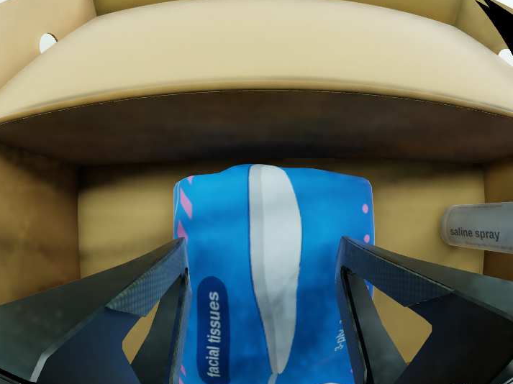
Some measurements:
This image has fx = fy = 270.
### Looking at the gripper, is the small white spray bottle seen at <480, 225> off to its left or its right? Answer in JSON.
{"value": "right"}

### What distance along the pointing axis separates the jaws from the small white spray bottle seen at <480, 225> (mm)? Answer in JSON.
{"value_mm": 9}

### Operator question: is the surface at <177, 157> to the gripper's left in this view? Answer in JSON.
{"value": true}

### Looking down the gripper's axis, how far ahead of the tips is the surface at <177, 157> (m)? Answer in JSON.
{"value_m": 0.058}

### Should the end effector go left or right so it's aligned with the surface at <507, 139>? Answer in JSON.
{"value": "right"}

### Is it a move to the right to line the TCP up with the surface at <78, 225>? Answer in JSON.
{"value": false}

